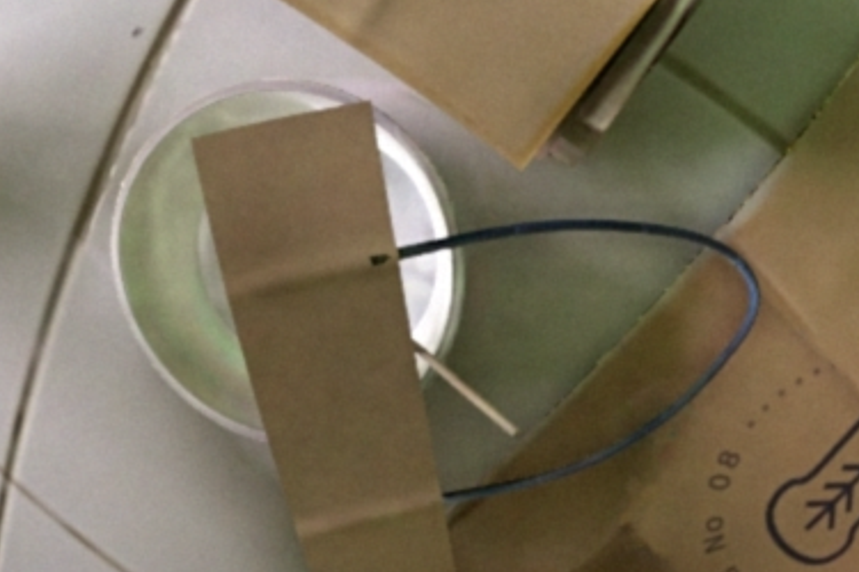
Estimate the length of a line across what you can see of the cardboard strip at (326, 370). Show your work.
Physical size ≈ 4.4 cm
Edges: (252, 386), (414, 353)
Apparent size = √((414 - 252)² + (386 - 353)²) = 165 px
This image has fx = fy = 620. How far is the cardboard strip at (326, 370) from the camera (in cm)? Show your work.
Distance from the camera = focal length · physical size / apparent size = 620 · 4.4 / 165 = 16.5 cm
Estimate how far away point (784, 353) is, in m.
0.191
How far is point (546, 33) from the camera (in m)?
0.101
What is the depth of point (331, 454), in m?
0.170
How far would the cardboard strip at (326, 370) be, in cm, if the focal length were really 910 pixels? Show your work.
Distance from the camera = focal length · physical size / apparent size = 910 · 4.4 / 165 = 24.3 cm
